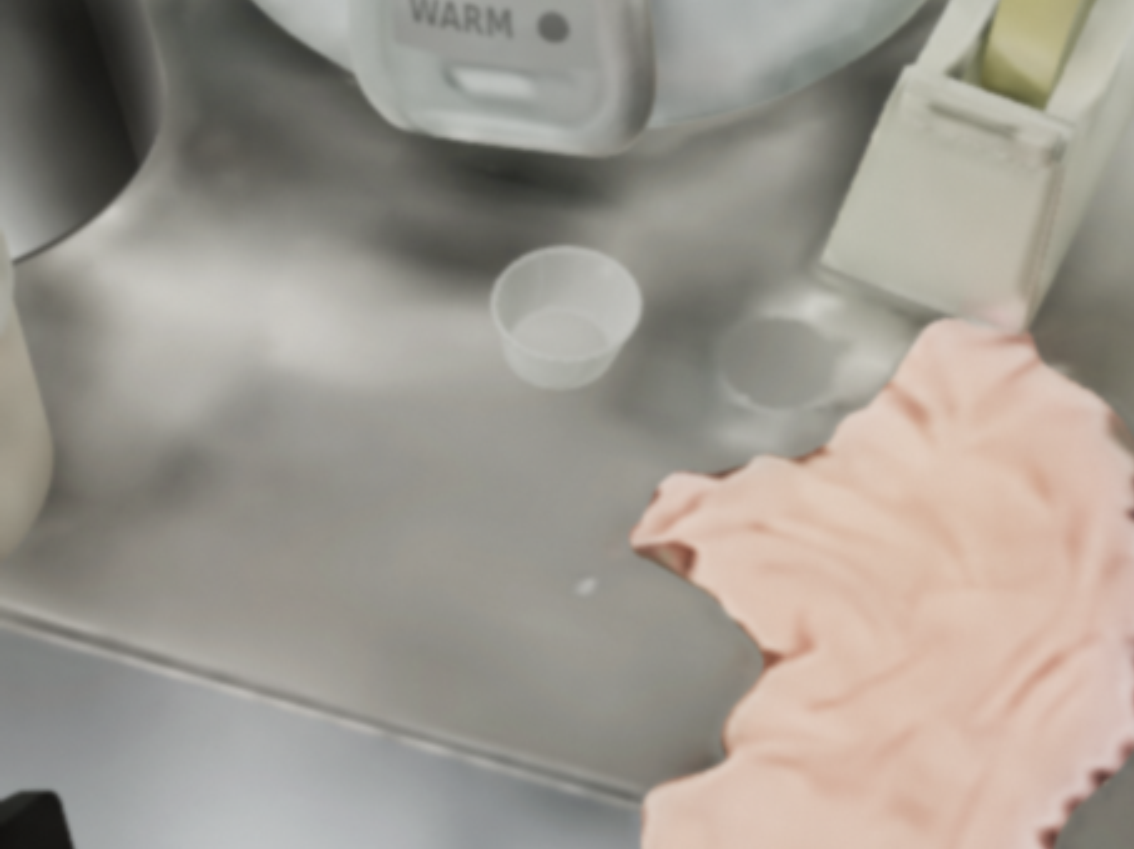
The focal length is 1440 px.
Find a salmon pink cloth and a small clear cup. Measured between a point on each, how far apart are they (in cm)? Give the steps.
Salmon pink cloth: pixel (912, 617), depth ≈ 45.7 cm
Small clear cup: pixel (551, 321), depth ≈ 52.0 cm
Gap across the image ≈ 15.8 cm
Depth gap = 52.0 - 45.7 = 6.3 cm
Distance = √(gap across the image² + depth gap²) = √(15.8² + 6.3²) = 17.0 cm
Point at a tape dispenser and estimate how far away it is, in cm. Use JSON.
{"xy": [950, 226], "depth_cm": 50.3}
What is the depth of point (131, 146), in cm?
53.2
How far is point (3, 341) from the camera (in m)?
0.415
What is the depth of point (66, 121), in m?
0.495
